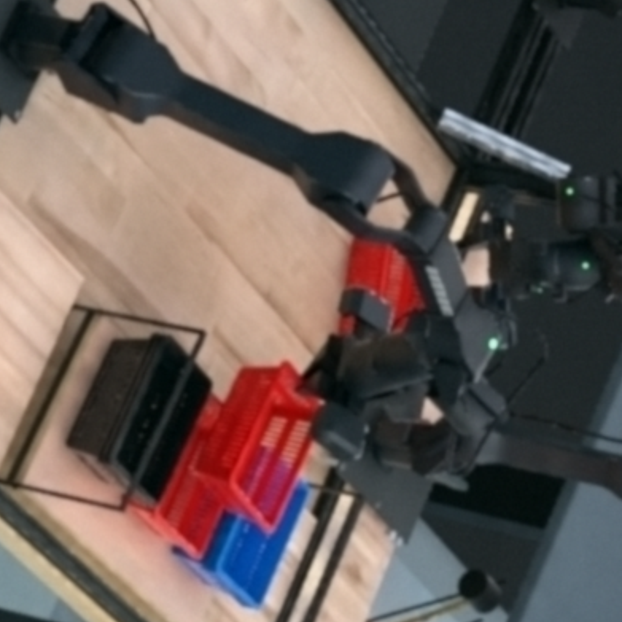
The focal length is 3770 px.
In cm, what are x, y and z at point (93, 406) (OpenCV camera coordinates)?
(-22.8, 10.0, 395.4)

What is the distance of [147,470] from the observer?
13.147ft

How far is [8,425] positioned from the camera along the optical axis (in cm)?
391.8

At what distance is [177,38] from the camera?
4.088m

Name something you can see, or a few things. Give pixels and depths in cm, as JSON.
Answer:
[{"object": "red basket", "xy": [247, 433], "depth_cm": 397.5}, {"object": "blue basket", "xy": [252, 600], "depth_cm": 417.1}]

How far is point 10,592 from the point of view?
17.307 ft

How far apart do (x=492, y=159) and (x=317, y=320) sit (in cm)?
40.0

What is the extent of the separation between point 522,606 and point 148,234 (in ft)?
3.261

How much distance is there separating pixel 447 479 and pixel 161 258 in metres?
0.639

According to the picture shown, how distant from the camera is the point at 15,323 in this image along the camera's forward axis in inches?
153.53

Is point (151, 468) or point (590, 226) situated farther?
point (590, 226)

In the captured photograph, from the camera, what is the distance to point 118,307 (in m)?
4.077

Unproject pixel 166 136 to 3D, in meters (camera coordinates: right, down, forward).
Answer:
(-0.157, -0.190, 4.100)

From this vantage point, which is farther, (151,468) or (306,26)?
(306,26)

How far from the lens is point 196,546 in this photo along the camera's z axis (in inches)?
161.46

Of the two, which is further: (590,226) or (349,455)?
(590,226)

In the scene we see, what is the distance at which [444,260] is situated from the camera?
12.325ft

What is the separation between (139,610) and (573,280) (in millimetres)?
631
